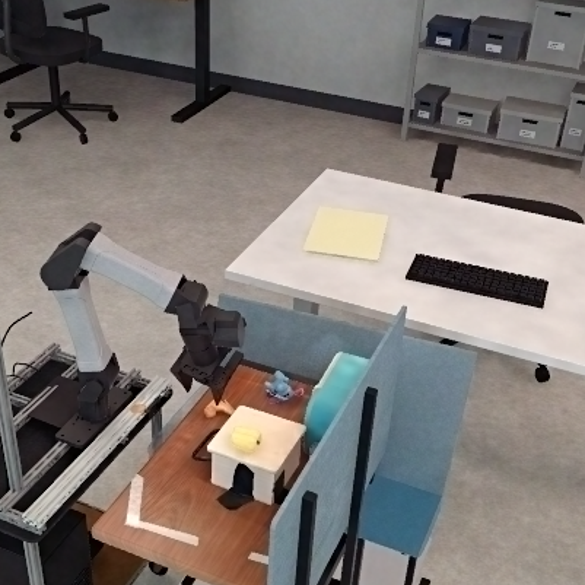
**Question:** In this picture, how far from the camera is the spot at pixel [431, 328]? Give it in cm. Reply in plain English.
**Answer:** Close to 218cm.

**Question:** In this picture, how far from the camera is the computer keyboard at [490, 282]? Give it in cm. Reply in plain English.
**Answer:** Close to 234cm.

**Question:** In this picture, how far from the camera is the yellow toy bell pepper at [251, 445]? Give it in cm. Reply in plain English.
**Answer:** Close to 166cm.

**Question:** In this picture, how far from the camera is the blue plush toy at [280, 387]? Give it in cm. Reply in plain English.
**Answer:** Close to 196cm.

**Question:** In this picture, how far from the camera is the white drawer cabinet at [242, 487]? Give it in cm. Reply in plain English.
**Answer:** Close to 172cm.

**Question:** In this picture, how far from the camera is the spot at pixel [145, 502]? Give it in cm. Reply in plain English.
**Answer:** Close to 170cm.

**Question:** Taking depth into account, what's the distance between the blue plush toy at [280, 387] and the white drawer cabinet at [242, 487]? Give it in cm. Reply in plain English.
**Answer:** Approximately 30cm.

